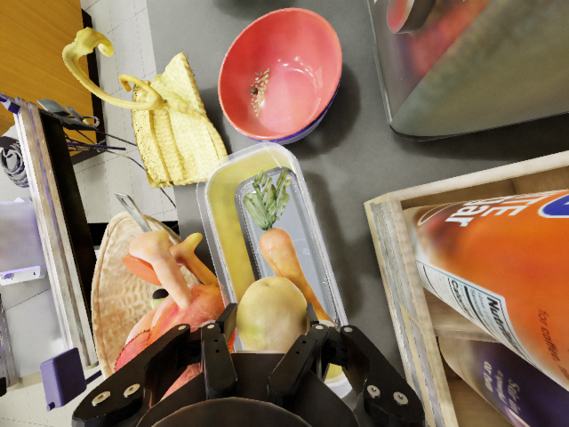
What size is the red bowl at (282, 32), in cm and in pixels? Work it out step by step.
True span ~ 13.1 cm
Edges: (233, 42), (327, 105)
Span in pixels = sqrt((327 - 233)**2 + (105 - 42)**2) = 113 px
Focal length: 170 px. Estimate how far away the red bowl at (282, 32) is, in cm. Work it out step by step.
Distance from the camera = focal length * true span / span in pixels = 170 * 13.1 / 113 = 19.7 cm
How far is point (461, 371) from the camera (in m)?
0.143
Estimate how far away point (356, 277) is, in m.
0.204
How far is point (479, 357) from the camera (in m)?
0.128
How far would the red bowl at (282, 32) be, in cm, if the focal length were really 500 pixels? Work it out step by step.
Distance from the camera = focal length * true span / span in pixels = 500 * 13.1 / 113 = 58.0 cm
